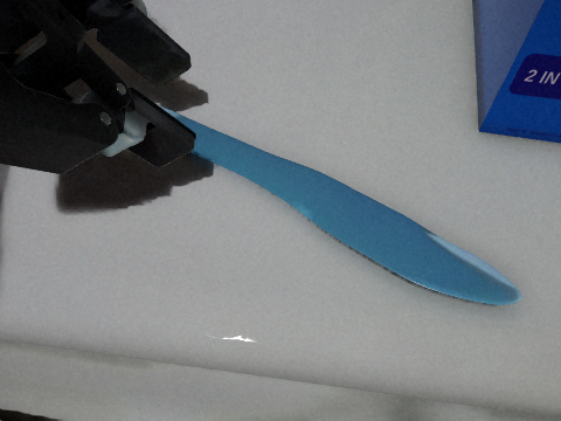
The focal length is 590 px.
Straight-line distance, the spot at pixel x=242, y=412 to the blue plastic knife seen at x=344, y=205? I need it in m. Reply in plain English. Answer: 0.108 meters
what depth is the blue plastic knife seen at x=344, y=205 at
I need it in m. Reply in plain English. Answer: I'd say 0.281 meters.
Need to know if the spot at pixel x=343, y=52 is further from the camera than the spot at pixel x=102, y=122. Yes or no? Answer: Yes.
